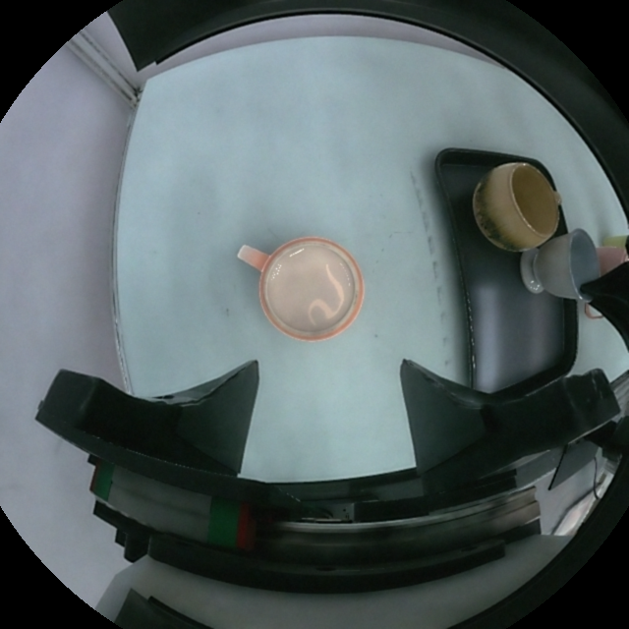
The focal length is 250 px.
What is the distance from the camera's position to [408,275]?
274 millimetres

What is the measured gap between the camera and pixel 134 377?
28.9cm

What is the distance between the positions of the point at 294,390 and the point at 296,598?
0.277 m

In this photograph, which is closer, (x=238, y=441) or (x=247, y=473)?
(x=238, y=441)

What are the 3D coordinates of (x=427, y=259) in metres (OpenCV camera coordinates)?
(0.131, -0.064, 0.272)

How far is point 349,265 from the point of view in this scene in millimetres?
185

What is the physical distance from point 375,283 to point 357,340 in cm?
6.7

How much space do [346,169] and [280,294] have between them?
0.610 ft

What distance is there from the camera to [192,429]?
7.1cm

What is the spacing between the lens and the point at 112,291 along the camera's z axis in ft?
1.083

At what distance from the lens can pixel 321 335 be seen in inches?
7.47

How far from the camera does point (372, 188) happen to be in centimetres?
26.8

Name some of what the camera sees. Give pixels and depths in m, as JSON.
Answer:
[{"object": "grey mug", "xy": [539, 273], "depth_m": 0.227}, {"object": "cream orange cup", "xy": [316, 284], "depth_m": 0.189}, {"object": "tan round mug", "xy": [517, 197], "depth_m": 0.235}]

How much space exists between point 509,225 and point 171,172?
0.413 m

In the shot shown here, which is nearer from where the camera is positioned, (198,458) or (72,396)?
(72,396)

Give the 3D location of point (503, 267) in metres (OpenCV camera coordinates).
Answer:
(0.251, -0.062, 0.268)

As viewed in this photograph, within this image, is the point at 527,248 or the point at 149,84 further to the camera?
the point at 149,84

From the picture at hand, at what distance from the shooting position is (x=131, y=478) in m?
0.026
